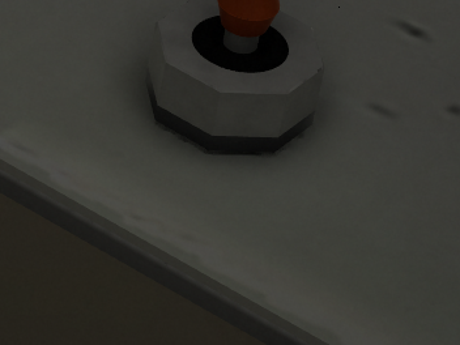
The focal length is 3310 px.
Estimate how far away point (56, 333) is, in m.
0.53
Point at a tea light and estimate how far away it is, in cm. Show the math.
Position in the image: (242, 76)
Opposite edges: (185, 2), (289, 141)
Size in the image = √((289 - 185)² + (141 - 2)²) = 174 px
Actual size ≈ 3.1 cm
Depth = focal length · actual size / size in the image = 3310 · 3.1 / 174 = 59.0 cm
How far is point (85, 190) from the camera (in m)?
0.56
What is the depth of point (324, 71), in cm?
59.2
